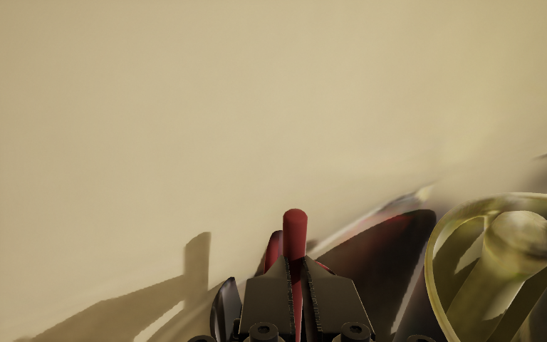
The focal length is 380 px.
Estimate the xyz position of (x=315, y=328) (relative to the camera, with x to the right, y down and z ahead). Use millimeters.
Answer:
(10, 38, 91)

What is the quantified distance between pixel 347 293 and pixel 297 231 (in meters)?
0.03

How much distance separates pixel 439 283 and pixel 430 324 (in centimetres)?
8.9

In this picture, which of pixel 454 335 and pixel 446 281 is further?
pixel 446 281

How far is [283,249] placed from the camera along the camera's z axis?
0.14 metres

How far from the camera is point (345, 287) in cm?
10.7

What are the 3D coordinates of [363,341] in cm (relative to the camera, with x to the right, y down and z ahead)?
(1.8, 3.5, 7.7)

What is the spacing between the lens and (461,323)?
219mm

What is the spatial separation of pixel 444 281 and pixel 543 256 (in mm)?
69

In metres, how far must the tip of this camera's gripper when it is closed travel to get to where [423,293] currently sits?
0.06

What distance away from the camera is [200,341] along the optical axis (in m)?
0.08

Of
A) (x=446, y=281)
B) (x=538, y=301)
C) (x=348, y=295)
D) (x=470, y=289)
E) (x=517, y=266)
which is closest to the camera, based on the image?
(x=348, y=295)

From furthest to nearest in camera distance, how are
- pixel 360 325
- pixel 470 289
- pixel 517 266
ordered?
pixel 470 289, pixel 517 266, pixel 360 325

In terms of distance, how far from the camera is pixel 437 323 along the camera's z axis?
0.15m

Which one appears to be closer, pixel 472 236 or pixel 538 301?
pixel 538 301

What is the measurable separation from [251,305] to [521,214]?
0.15m

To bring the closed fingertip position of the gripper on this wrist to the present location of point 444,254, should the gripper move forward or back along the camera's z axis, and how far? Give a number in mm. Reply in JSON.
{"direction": "forward", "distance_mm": 59}

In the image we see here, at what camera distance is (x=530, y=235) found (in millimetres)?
172

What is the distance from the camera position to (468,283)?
21.1cm

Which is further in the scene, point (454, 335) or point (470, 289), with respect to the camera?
point (470, 289)

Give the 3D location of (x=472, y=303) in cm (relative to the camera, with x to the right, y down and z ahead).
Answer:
(11.0, 7.4, 20.8)

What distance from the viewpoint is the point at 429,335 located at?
153mm

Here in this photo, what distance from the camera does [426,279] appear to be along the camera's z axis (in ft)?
0.51

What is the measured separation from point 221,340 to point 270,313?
0.377ft

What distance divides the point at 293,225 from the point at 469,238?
0.432ft

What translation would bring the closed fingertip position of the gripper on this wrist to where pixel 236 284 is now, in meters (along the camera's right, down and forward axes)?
(-0.027, 0.024, 0.046)

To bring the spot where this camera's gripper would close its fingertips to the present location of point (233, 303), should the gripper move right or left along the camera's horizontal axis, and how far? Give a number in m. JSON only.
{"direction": "left", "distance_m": 0.029}
